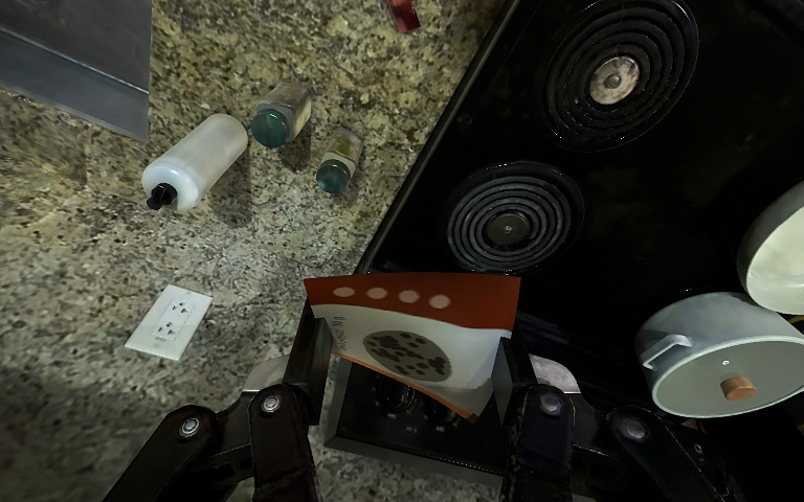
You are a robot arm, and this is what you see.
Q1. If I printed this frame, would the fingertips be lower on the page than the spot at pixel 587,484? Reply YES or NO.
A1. NO

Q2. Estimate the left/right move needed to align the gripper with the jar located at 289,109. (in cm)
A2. left by 14.0 cm

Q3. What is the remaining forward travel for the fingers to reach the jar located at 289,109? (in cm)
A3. 36.9 cm

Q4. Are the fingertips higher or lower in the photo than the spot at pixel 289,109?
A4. lower

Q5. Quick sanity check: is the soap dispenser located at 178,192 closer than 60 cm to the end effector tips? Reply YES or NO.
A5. YES

